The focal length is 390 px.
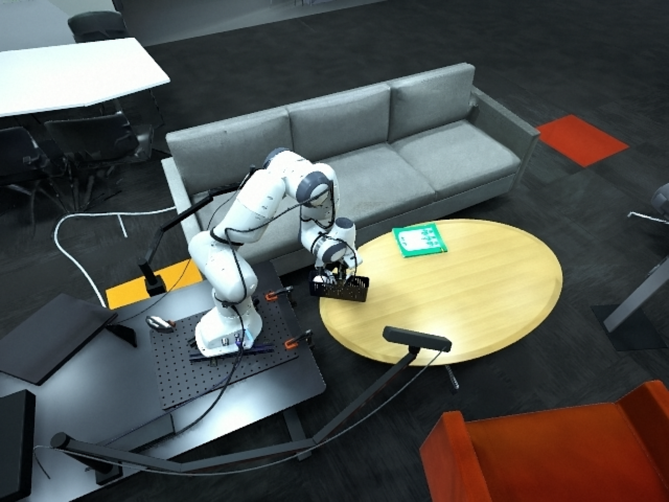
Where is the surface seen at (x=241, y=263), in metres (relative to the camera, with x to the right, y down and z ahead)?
(-0.250, 0.032, 1.056)

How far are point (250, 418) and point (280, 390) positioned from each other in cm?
12.3

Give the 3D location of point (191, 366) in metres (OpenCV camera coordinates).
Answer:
(-0.475, 0.385, 1.302)

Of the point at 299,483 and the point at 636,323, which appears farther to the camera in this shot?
the point at 636,323

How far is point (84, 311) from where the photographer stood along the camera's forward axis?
1.420 metres

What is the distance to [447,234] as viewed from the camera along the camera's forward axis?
201.5cm

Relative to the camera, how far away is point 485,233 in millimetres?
2024

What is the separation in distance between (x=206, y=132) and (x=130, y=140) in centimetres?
59.9

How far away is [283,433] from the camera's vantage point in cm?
188.8

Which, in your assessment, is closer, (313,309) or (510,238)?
(510,238)

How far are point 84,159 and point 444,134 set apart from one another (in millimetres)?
2406

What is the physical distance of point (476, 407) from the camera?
1973mm

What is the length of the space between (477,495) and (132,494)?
57.65 inches

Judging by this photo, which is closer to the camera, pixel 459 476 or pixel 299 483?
pixel 459 476

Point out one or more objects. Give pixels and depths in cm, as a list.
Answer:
- black rectangular slab (55, 342): 133.7 cm
- black angular slab (114, 329): 136.8 cm
- green book (427, 244): 195.1 cm

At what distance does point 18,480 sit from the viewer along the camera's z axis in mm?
1040

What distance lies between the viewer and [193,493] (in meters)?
1.724

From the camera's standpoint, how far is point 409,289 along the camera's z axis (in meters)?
1.784
